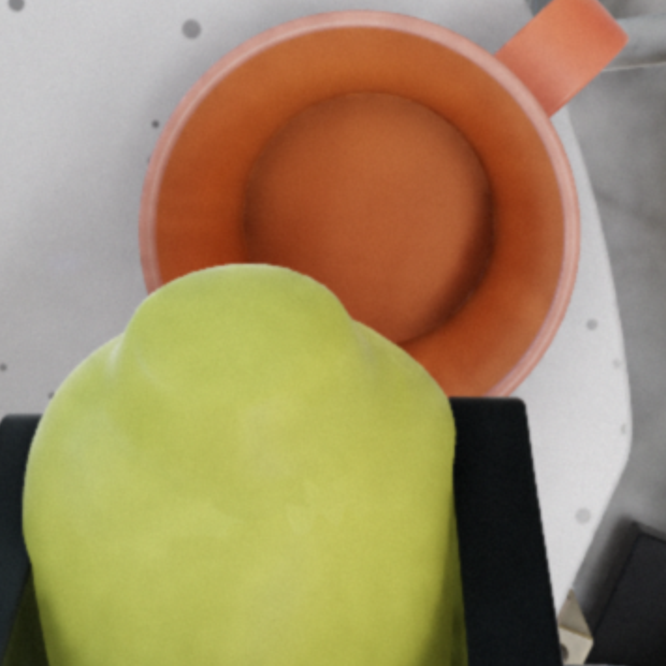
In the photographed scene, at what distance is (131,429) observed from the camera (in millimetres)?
86

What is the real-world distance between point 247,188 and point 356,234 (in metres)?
0.02

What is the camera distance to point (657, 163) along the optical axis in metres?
0.74

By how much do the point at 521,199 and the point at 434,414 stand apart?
0.09 meters

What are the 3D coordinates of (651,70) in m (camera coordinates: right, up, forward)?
(0.197, 0.162, 0.734)

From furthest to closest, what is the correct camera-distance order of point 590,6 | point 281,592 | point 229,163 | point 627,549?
point 627,549
point 229,163
point 590,6
point 281,592

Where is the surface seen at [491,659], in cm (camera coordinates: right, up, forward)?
(1.1, -2.2, 8.2)

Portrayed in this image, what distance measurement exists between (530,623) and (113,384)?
3.4cm

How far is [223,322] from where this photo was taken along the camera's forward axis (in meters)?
0.09

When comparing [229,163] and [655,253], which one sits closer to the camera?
[229,163]

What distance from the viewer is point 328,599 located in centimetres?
8.3

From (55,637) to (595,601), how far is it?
721 mm

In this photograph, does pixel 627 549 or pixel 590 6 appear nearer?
pixel 590 6

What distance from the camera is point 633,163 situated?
0.74 meters

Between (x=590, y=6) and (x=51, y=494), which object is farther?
(x=590, y=6)

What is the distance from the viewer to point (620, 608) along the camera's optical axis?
0.75 m

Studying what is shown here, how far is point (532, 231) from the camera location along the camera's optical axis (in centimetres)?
17.2

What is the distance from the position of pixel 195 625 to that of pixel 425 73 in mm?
108

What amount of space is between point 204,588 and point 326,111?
0.407 feet

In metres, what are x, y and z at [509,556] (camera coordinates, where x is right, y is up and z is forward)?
(0.013, -0.016, 0.088)

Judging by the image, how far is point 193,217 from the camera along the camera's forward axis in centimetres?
17.4

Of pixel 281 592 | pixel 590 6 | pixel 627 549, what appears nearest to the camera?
pixel 281 592

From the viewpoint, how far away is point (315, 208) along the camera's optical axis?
0.20 meters
